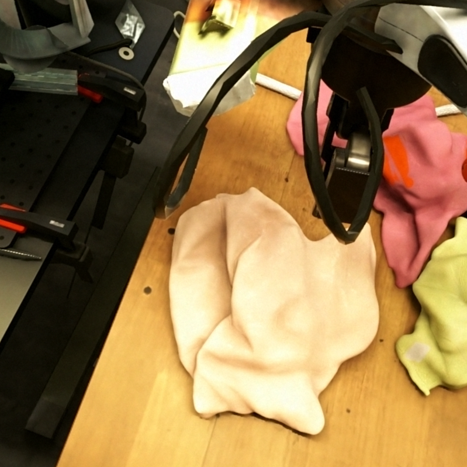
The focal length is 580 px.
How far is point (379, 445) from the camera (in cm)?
64.1
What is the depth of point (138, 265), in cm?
69.0
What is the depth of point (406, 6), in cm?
24.1
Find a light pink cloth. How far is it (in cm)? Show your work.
Location: (246, 290)
Opposite edges: (169, 293), (378, 325)
Apparent size = sqrt((378 - 169)**2 + (325 - 293)**2) = 211 px
Actual size ~ 23.9 cm
Depth = focal length * actual size / apparent size = 580 * 23.9 / 211 = 65.7 cm
